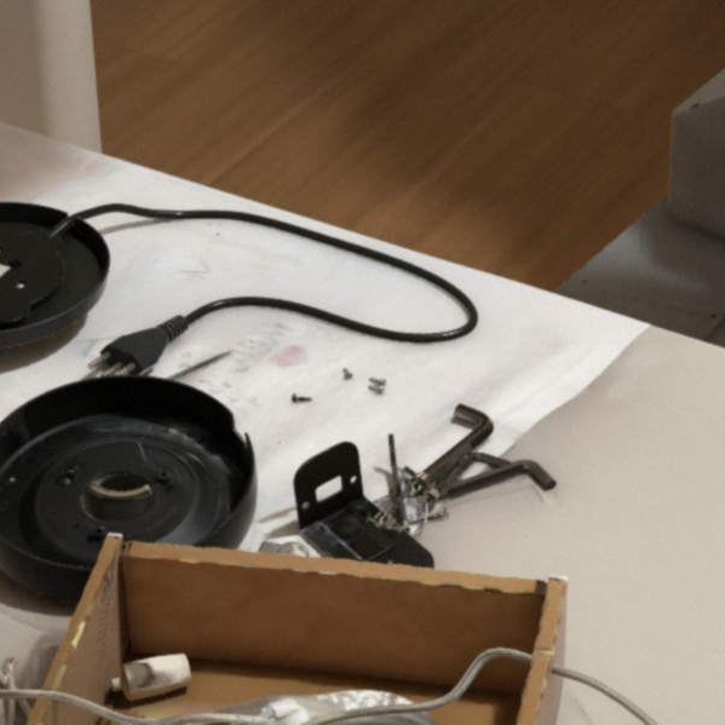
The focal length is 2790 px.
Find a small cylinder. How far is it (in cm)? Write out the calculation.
Position in the image: (162, 675)
Edges: (111, 685), (189, 668)
Size in the image = sqrt((189 - 111)^2 + (685 - 668)^2) = 80 px
True size ≈ 4.0 cm
Depth = focal length * true size / size in the image = 2790 * 4.0 / 80 = 139.5 cm
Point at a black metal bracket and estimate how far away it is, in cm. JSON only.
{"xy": [339, 540], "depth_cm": 149.8}
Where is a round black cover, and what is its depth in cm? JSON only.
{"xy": [153, 443], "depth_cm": 154.5}
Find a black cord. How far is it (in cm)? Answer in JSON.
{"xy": [391, 262], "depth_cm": 173.1}
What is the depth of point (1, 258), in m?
1.69
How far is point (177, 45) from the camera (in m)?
3.51
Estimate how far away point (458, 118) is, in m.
3.36
